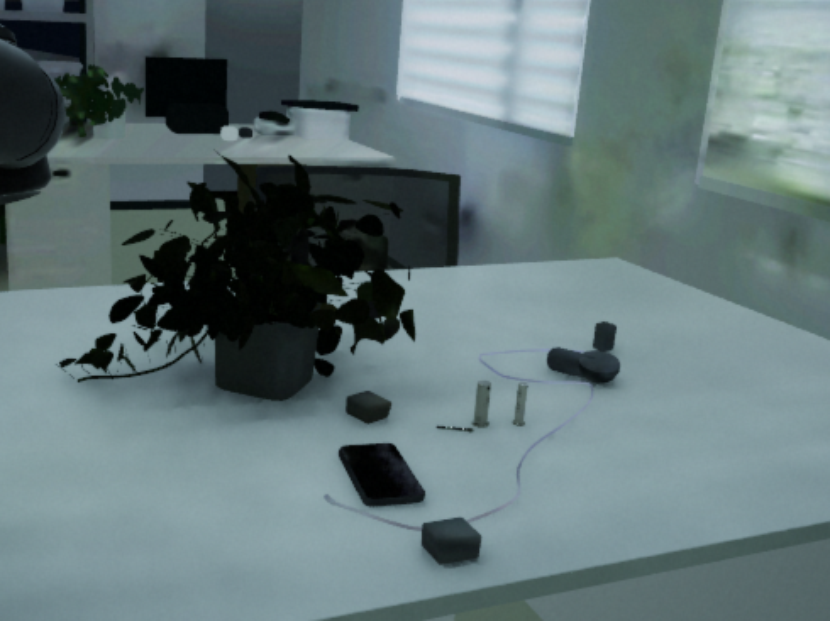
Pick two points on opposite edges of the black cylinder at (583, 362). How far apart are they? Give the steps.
Actual size ≈ 11.8 cm
Edge pixels: (549, 352), (618, 373)
Apparent size = √((618 − 549)² + (373 − 352)²) = 72 px
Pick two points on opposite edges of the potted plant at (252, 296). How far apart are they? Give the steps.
Actual size ≈ 32.0 cm
Edge pixels: (243, 394), (263, 183)
Apparent size = √((263 − 243)² + (394 − 183)²) = 212 px
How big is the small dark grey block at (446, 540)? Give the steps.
Actual size ≈ 6.5 cm
Edge pixels: (422, 545), (480, 535)
Apparent size = √((480 − 422)² + (545 − 535)²) = 59 px
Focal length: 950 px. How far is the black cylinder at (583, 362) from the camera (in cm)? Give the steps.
Distance = focal length × actual size / apparent size = 950 × 11.8 / 72 = 155.7 cm
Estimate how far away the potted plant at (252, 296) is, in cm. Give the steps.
Distance = focal length × actual size / apparent size = 950 × 32.0 / 212 = 143.4 cm
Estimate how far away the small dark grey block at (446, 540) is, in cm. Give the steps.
Distance = focal length × actual size / apparent size = 950 × 6.5 / 59 = 104.7 cm
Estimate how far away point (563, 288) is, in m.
2.111
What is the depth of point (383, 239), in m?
2.227
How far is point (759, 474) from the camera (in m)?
1.263
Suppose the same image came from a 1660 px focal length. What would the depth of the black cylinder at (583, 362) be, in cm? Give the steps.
Distance = focal length × actual size / apparent size = 1660 × 11.8 / 72 = 272.1 cm
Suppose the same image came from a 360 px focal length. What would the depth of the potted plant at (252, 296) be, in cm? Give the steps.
Distance = focal length × actual size / apparent size = 360 × 32.0 / 212 = 54.3 cm
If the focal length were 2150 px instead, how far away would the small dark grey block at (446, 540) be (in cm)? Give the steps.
Distance = focal length × actual size / apparent size = 2150 × 6.5 / 59 = 236.9 cm
